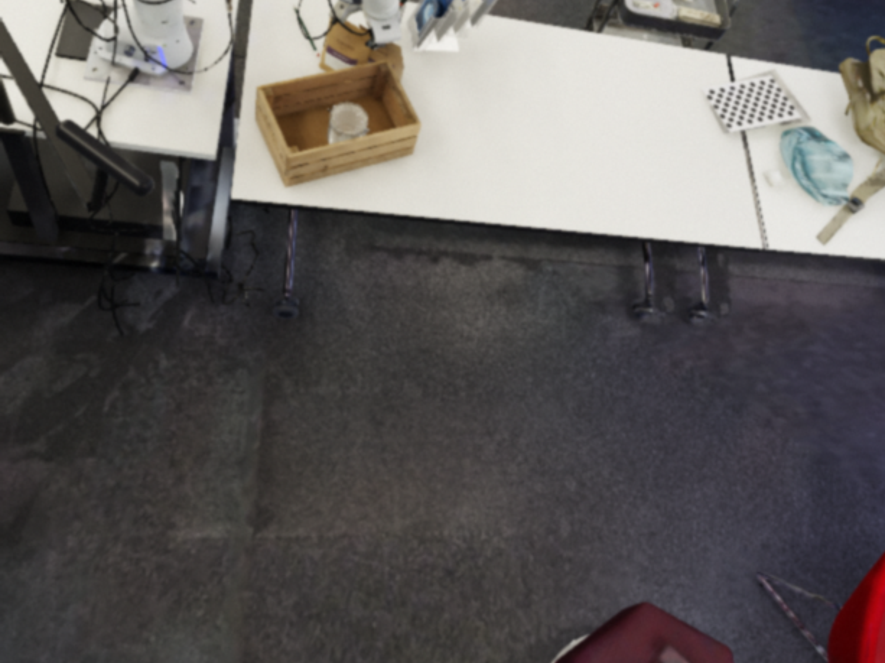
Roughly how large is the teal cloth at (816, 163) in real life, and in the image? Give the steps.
Actual size ≈ 28.3 cm
Opposite edges: (782, 134), (847, 189)
Size in the image = √((847 - 782)² + (189 - 134)²) = 85 px
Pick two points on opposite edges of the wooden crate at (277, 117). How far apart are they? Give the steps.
Actual size ≈ 37.9 cm
Opposite edges: (264, 139), (409, 101)
Size in the image = √((409 - 264)² + (139 - 101)²) = 150 px
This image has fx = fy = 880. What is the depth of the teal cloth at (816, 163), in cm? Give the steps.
Depth = focal length · actual size / size in the image = 880 · 28.3 / 85 = 293.0 cm
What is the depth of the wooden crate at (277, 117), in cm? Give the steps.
Depth = focal length · actual size / size in the image = 880 · 37.9 / 150 = 222.3 cm
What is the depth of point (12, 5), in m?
2.202
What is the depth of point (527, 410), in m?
2.942
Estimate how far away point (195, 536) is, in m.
2.465
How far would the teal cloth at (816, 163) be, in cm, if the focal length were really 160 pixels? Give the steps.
Depth = focal length · actual size / size in the image = 160 · 28.3 / 85 = 53.3 cm
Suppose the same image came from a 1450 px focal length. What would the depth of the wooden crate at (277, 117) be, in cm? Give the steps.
Depth = focal length · actual size / size in the image = 1450 · 37.9 / 150 = 366.4 cm
